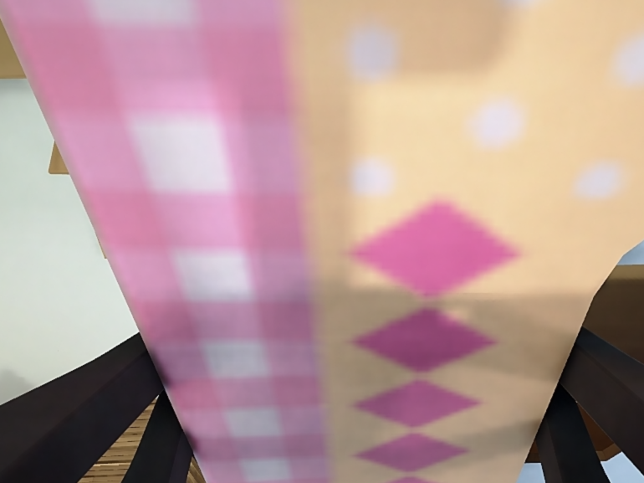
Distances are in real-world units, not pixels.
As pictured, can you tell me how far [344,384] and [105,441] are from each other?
0.126 feet

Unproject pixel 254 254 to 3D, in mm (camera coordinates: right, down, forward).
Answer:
(-9, 2, 72)

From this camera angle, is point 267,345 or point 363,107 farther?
point 267,345

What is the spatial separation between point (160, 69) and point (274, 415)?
2.62 inches

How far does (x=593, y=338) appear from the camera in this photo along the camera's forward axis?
0.087 metres

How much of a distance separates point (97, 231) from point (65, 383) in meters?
0.023

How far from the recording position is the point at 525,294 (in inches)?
3.00

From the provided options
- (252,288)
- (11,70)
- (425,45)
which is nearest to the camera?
(425,45)

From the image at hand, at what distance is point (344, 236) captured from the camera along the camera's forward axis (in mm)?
70

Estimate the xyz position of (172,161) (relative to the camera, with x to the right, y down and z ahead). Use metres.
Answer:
(-0.017, -0.009, 0.062)

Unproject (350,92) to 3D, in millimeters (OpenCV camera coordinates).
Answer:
(3, -16, 57)

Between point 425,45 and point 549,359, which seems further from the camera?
point 549,359

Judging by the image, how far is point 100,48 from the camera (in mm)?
54

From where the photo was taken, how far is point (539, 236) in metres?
0.069

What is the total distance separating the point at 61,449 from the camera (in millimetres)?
66

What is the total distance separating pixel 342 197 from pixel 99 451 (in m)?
0.049

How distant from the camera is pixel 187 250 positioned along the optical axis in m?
0.072

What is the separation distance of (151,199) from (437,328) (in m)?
0.046

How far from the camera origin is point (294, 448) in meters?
0.106

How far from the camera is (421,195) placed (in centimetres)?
6.5

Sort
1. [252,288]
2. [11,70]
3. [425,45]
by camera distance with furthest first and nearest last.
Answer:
1. [11,70]
2. [252,288]
3. [425,45]

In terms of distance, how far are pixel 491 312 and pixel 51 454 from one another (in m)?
0.062

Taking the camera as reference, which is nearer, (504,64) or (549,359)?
(504,64)
